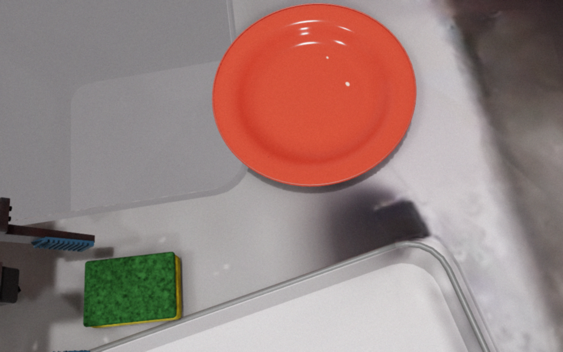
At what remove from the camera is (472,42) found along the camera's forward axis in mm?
545

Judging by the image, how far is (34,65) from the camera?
764 mm

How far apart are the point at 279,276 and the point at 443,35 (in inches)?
11.18

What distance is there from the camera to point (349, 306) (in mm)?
506

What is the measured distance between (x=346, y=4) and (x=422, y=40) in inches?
3.41

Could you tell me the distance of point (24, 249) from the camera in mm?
524

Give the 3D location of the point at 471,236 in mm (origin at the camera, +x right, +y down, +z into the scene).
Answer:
(164, 52, 484)

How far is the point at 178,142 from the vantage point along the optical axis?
793 mm

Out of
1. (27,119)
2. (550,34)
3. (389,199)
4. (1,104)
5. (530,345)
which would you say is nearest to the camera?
(530,345)

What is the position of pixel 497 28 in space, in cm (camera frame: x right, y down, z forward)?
(21.1, -14.4, 54.7)

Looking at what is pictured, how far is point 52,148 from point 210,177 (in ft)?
0.74

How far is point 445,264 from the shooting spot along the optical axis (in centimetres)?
47.5

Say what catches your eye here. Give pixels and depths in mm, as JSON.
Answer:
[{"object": "red plate", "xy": [328, 126], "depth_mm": 524}]

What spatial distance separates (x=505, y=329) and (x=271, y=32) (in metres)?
0.34

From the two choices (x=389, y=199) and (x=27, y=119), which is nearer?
(x=389, y=199)

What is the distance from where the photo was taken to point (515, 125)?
1.682 feet

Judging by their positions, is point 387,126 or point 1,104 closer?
point 387,126

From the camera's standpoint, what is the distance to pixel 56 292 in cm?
50.7
